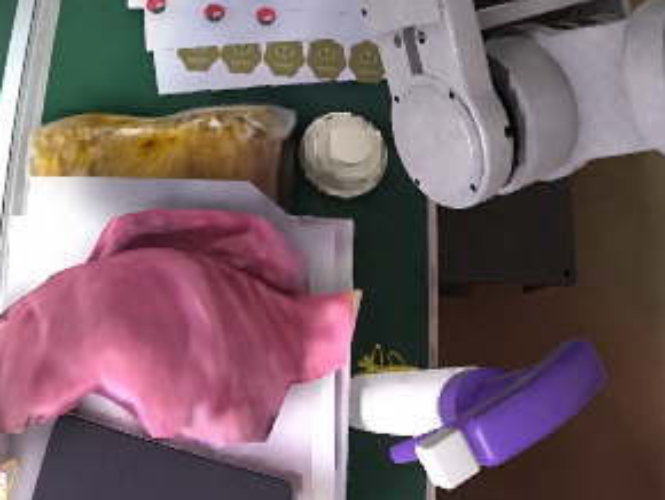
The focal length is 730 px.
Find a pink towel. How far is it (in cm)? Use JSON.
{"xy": [170, 326], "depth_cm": 36.9}
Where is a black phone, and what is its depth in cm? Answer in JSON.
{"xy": [212, 496], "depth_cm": 43.1}
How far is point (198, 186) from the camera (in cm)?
48.8
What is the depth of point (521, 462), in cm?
131.6
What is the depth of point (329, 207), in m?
0.60
